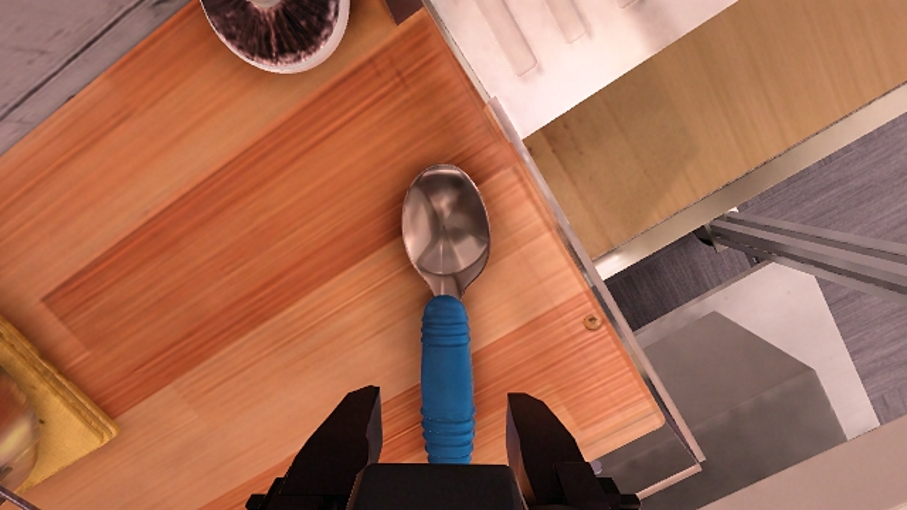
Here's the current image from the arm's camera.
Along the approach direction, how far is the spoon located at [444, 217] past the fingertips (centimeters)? The spoon located at [444, 217]: 2.9 centimeters.
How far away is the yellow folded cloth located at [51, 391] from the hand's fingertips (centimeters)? About 17.7 centimeters straight-line.
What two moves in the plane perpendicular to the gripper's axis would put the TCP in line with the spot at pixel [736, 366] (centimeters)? The gripper should go 32.0 centimeters right and 12.5 centimeters down.
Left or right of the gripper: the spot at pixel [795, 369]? For the spot at pixel [795, 369], it's right.
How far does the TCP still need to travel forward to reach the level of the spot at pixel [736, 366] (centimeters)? Around 26.7 centimeters to go.
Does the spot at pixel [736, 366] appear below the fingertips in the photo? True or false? False.
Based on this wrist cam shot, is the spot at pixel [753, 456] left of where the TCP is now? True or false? False.
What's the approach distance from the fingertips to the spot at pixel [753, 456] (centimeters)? Still 22.2 centimeters.
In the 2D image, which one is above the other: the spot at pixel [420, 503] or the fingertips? The fingertips appear above the spot at pixel [420, 503] in the 2D image.
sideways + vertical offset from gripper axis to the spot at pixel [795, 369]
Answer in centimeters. Move 34.9 centimeters right and 10.7 centimeters down.
